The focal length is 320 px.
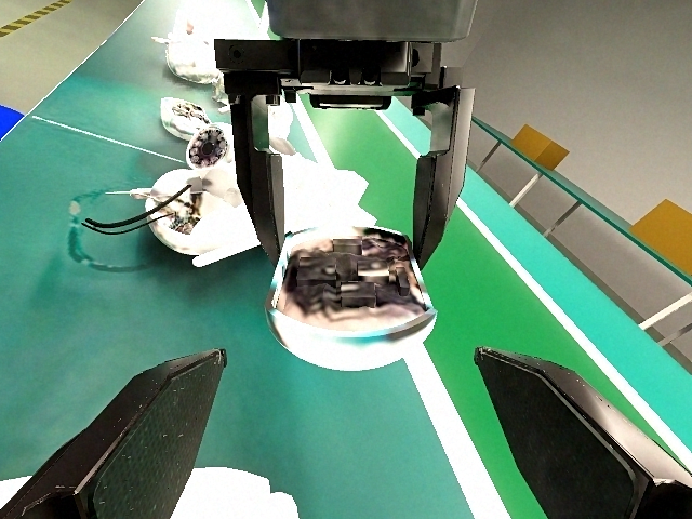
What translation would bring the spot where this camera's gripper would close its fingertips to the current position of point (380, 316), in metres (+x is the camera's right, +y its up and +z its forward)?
(0.011, 0.009, 0.016)

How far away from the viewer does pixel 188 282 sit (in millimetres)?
291

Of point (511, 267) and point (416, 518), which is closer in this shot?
point (416, 518)

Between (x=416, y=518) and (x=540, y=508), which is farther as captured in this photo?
(x=540, y=508)

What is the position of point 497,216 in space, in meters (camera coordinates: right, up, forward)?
(0.474, 0.133, 0.998)

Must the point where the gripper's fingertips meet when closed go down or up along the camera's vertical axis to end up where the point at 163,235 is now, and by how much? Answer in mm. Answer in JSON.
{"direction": "up", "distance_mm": 50}

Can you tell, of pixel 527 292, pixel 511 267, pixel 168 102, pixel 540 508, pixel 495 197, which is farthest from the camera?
pixel 495 197

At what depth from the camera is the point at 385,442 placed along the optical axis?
0.873ft

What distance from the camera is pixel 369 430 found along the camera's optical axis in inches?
10.52

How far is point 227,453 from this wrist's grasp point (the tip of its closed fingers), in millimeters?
166

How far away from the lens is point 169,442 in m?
0.07

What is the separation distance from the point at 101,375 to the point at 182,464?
18.6 centimetres

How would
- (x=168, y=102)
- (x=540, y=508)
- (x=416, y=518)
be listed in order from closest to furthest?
(x=416, y=518) < (x=540, y=508) < (x=168, y=102)

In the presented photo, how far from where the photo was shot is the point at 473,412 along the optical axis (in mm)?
338

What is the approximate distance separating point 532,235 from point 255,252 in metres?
0.98

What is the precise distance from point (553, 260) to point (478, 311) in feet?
1.93

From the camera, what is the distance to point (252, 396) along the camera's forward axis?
9.57 inches

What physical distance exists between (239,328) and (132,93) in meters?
0.45

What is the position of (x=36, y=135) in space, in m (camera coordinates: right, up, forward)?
(-0.325, 0.130, 0.335)

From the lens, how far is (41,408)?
18.3 cm

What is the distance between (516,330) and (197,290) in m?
0.47

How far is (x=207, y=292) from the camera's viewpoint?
292 millimetres

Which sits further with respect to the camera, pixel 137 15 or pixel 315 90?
pixel 137 15

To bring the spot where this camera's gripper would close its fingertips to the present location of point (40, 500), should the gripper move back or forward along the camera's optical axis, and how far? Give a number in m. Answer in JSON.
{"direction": "back", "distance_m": 0.057}

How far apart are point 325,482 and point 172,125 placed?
466 mm

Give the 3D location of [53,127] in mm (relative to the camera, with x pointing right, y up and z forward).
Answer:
(-326, 148, 357)

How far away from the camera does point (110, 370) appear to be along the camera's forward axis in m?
0.21
